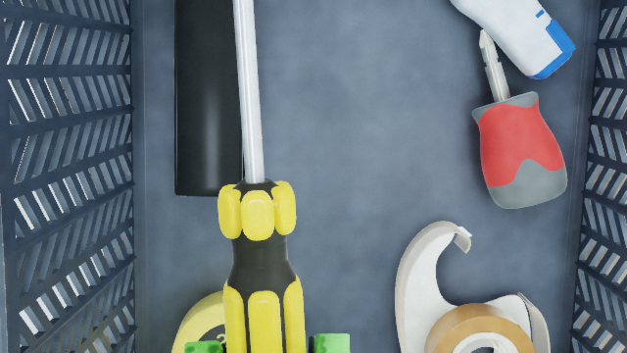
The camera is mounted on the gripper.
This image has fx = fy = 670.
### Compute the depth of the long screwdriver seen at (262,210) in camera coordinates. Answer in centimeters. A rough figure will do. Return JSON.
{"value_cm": 13}

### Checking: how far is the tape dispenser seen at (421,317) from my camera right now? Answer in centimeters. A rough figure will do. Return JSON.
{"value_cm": 31}

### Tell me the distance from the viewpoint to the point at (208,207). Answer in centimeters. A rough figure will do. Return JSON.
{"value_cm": 31}

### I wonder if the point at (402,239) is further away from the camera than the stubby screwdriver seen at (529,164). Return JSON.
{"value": true}

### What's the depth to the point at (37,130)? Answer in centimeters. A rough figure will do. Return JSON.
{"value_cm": 20}

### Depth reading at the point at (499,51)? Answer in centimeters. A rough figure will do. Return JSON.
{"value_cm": 30}

